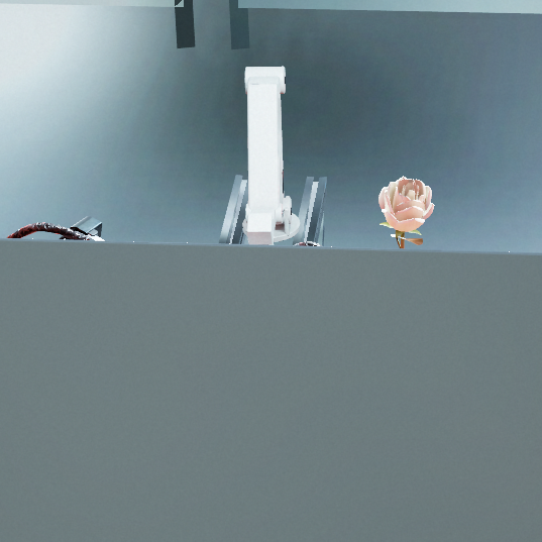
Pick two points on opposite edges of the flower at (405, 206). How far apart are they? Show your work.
Physical span ≈ 6.6 cm
Edges: (405, 177), (407, 241)
Apparent span = √((407 − 405)² + (241 − 177)²) = 64 px
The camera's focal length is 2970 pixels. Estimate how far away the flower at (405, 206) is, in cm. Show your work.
Distance = focal length × physical span / apparent span = 2970 × 6.6 / 64 = 306.3 cm
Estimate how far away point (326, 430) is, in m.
2.480
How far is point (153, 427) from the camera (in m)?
2.502
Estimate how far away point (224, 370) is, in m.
2.463
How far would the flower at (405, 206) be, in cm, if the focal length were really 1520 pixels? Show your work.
Distance = focal length × physical span / apparent span = 1520 × 6.6 / 64 = 156.8 cm
